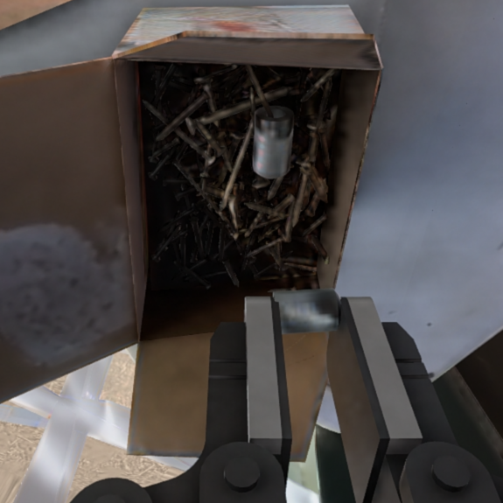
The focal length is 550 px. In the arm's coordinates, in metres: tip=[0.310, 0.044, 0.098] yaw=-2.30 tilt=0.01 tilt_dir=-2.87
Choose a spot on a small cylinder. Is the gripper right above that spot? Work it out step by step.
Small cylinder: pixel (275, 143)
Going straight down, the gripper lands at: (279, 195)
Error right in the picture: about -0.003 m
Error up in the picture: about 0.023 m
Picture right, in the arm's axes = (cos(yaw), sin(yaw)) = (cos(-2.30), sin(-2.30)) = (-0.666, -0.746)
Picture up, in the arm's axes = (-sin(yaw), cos(yaw)) = (0.746, -0.666)
Move = error right * picture right + error up * picture up = -0.003 * (-0.666, -0.746) + 0.023 * (0.746, -0.666) = (0.019, -0.013) m
New position = tip + move = (0.310, 0.044) + (0.019, -0.013) = (0.329, 0.031) m
Length of the move = sqrt(0.019^2 + (-0.013)^2) = 0.023 m
Lined up (within 0.02 m)? 0.023 >= 0.02, so no
